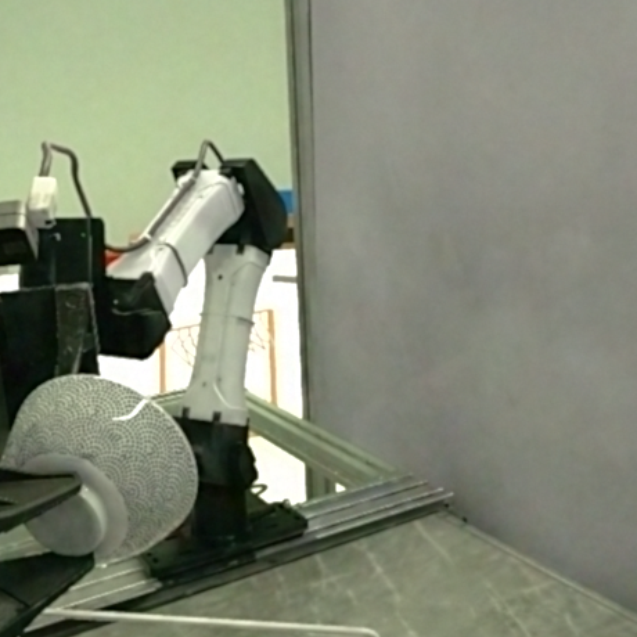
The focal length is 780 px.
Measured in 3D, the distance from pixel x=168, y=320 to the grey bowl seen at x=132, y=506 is 12.5 inches.
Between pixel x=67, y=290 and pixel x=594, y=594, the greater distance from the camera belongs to pixel x=594, y=594.
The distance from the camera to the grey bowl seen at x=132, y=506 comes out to 16.2 inches.
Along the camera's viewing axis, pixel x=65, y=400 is 16.5 inches out.
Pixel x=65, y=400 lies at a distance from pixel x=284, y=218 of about 20.1 inches.
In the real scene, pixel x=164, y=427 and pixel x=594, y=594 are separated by 22.0 inches, point to point.
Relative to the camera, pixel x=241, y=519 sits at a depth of 34.3 inches.
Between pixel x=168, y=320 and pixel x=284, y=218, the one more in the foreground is pixel x=168, y=320.
